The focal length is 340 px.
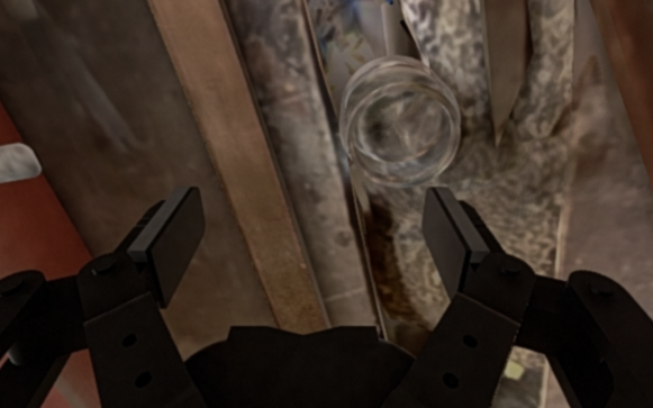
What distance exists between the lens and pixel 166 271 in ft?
0.346

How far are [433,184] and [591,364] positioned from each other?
204 millimetres

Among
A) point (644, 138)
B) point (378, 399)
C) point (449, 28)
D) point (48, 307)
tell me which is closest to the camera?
point (378, 399)

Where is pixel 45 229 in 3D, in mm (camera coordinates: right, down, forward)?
(-225, 15, 276)

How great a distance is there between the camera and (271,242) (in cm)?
28.6

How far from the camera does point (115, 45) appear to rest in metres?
0.221

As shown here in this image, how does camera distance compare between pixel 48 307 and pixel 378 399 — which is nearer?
pixel 378 399

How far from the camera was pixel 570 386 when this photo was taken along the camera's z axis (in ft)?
0.283

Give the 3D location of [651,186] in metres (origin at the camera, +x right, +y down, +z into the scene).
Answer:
(0.264, -0.020, 0.275)

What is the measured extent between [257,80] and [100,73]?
0.382 ft

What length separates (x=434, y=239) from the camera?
122 millimetres

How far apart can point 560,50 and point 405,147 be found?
0.124 metres

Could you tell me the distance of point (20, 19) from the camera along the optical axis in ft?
0.702

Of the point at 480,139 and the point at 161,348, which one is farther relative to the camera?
the point at 480,139

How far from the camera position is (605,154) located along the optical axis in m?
0.260

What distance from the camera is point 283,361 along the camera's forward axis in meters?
0.070

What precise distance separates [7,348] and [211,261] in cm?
24.4
